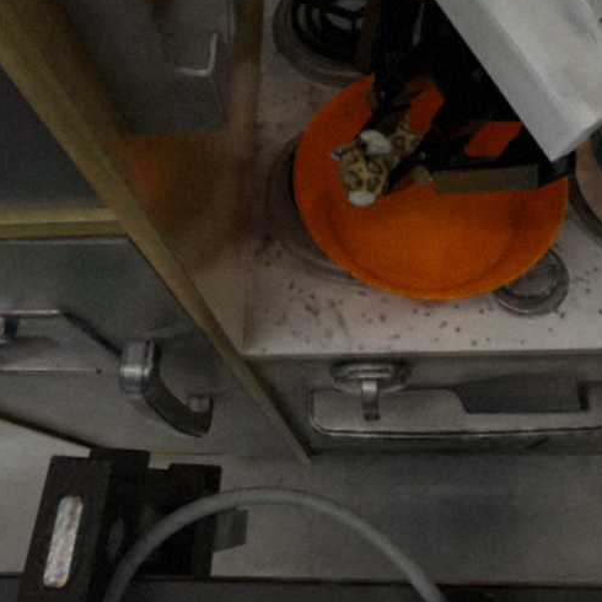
1. What's the 3D distance the point at (560, 600) to the point at (205, 118)?
0.167 metres
2. How far back from the lens is the point at (205, 118)?
0.175 metres
3. Am I right that the point at (178, 279) is closer to the camera than the point at (575, 184), or not? (yes/no)
Yes
4. What's the distance to the point at (274, 517) from the camera position?
0.889 metres
5. Guess how far the point at (560, 600) is from the lens.
0.173 metres
6. So is the point at (347, 278) further from the camera than 0.2 metres, would you say? (yes/no)
Yes
7. What is the direct line distance between the point at (274, 517) and the point at (347, 278)?
0.598 metres
